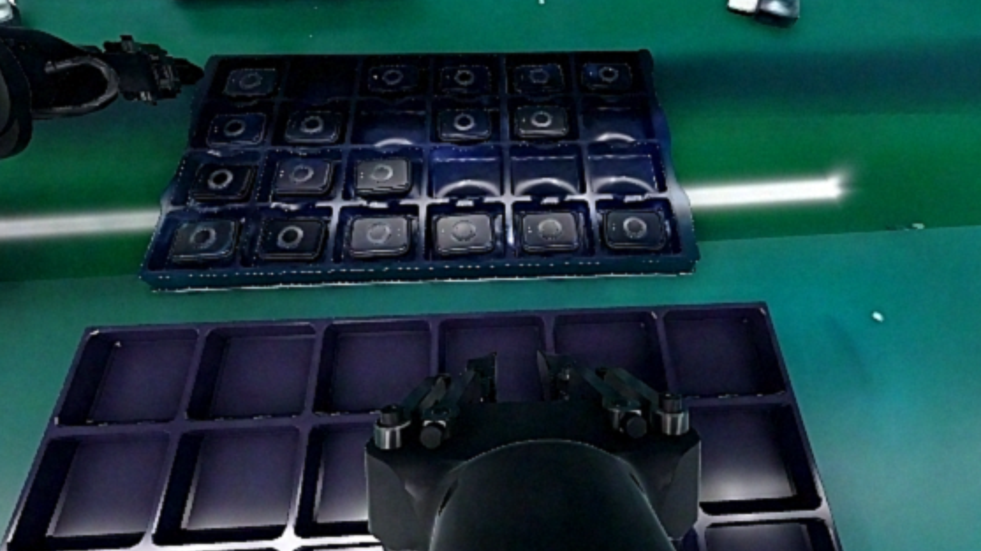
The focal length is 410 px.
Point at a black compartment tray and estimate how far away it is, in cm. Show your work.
Position in the image: (578, 173)
Edge pixels: (174, 174), (670, 157)
Size in pixels = √((670 − 174)² + (174 − 157)²) = 496 px
Physical size ≈ 45.1 cm
Depth = focal length × physical size / size in pixels = 410 × 45.1 / 496 = 37.3 cm
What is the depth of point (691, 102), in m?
0.43
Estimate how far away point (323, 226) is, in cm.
34.5
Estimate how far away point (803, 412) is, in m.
0.31
